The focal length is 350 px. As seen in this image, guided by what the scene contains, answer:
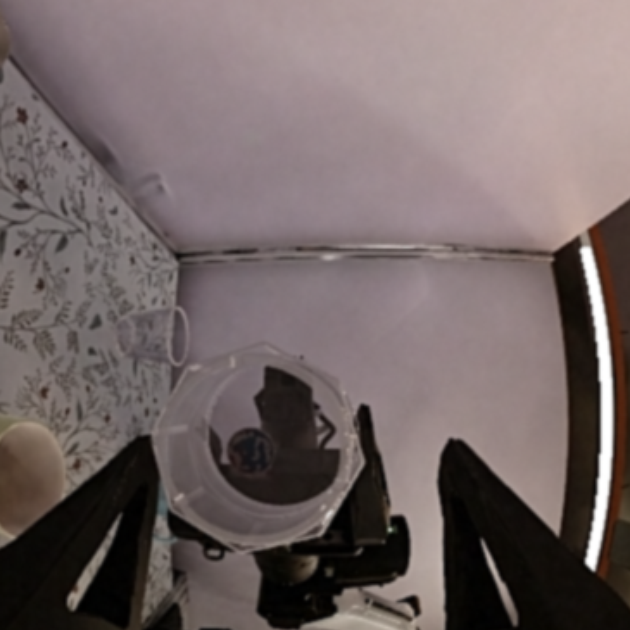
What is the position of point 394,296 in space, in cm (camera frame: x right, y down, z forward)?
(17.6, -4.2, 77.0)

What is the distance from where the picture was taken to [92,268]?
38.8cm

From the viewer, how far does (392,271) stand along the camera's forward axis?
30.81 inches

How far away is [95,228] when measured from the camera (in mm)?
392

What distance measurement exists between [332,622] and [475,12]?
613 mm

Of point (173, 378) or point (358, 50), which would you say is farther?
point (173, 378)

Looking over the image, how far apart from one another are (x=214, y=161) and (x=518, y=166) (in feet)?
1.543

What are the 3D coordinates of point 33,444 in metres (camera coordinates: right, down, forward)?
(-0.201, 0.094, 0.185)

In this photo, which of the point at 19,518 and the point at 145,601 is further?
the point at 145,601

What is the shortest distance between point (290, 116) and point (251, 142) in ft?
0.238

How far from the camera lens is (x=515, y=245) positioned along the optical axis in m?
0.764

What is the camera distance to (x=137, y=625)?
0.220 feet

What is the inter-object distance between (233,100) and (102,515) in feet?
1.376

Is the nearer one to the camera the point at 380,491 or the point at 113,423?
the point at 380,491

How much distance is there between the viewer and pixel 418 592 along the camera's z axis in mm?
613

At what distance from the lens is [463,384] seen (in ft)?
2.387

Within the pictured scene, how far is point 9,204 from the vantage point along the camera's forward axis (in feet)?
0.757
